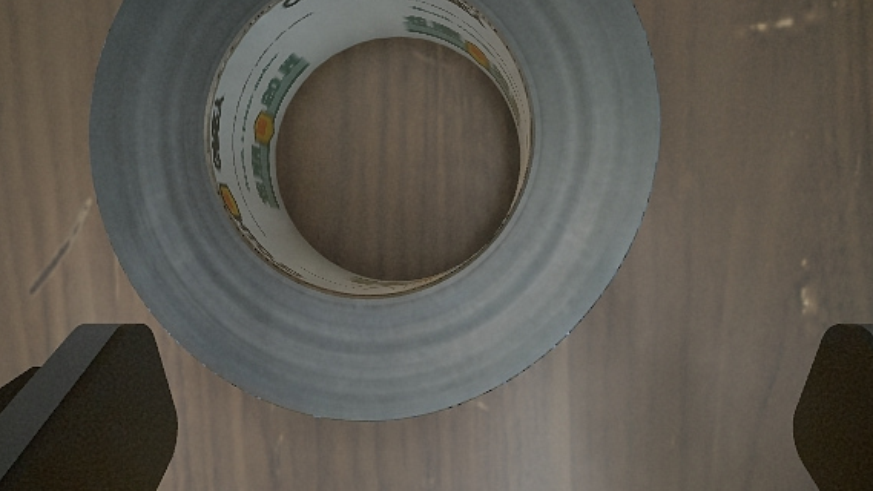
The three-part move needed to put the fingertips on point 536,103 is two centimetres to the right, one centimetre up and eight centimetres forward.
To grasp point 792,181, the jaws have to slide right.
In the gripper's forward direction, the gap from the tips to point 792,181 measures eleven centimetres.
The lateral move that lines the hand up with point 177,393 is nine centimetres to the left.
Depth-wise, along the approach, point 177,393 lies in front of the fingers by nine centimetres.
